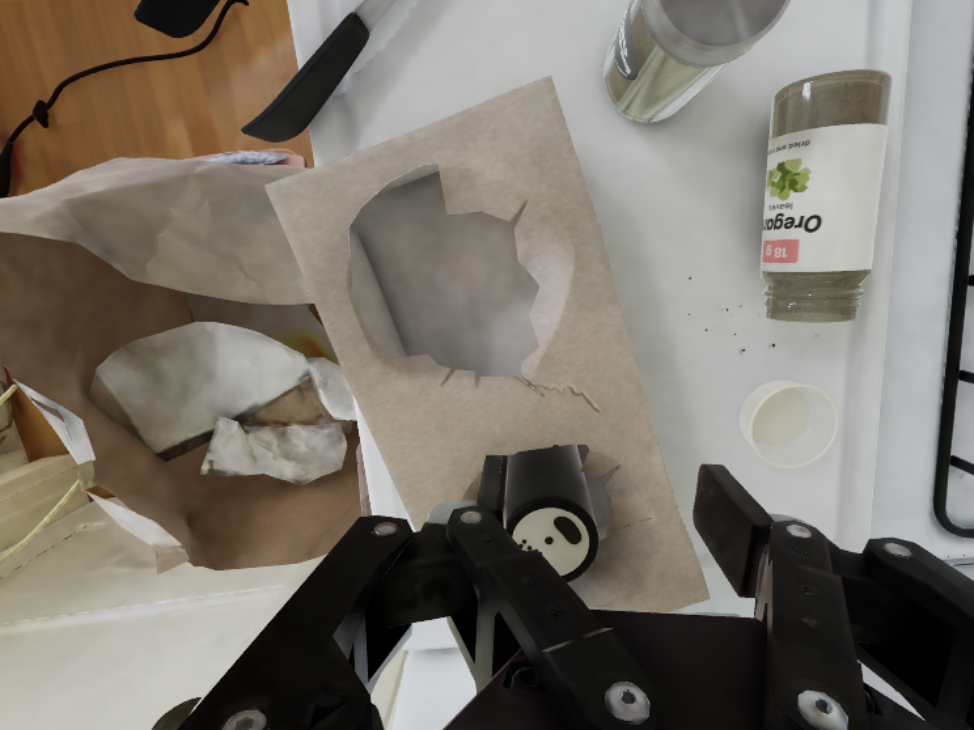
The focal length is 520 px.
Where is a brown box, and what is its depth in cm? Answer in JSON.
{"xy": [528, 351], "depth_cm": 27.2}
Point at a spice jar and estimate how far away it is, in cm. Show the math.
Pixel: (824, 241)
Opposite edges: (815, 322), (833, 72)
Size in the image = sqrt((833 - 815)**2 + (322 - 72)**2) = 251 px
Actual size ~ 10.1 cm
Depth = focal length * actual size / size in the image = 520 * 10.1 / 251 = 20.9 cm
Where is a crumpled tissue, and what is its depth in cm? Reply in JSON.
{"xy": [314, 457], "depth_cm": 52.8}
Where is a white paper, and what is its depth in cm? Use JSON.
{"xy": [186, 369], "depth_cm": 45.3}
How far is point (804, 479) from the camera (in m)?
0.291
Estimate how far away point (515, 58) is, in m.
0.242
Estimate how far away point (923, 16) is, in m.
0.274
